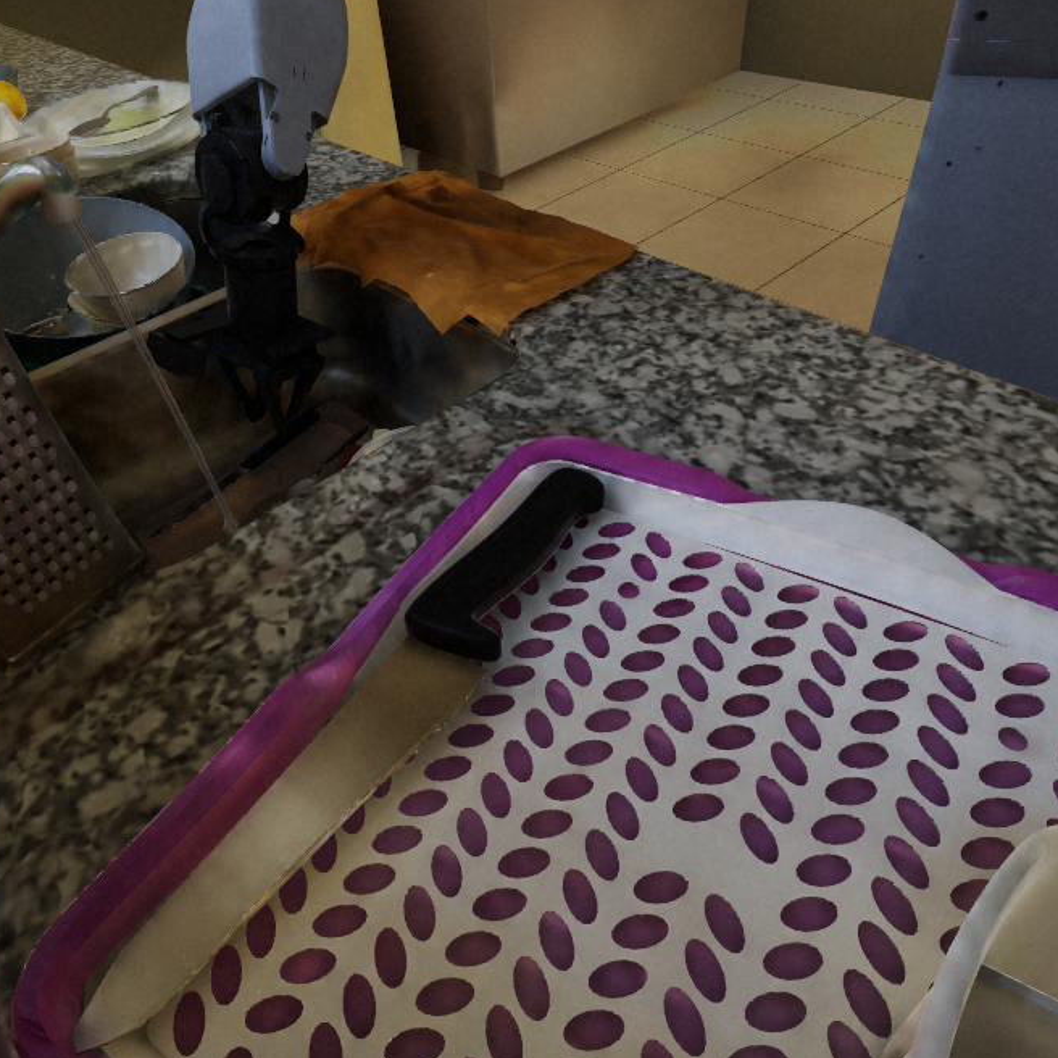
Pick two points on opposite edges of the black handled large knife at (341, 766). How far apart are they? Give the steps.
Real span: about 29.8 cm
Edges: (112, 1041), (587, 472)
Span in pixels = sqrt((587 - 112)^2 + (1041 - 472)^2) = 741 px
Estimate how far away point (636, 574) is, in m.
0.384
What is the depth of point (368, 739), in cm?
31.5
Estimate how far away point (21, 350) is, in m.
0.738
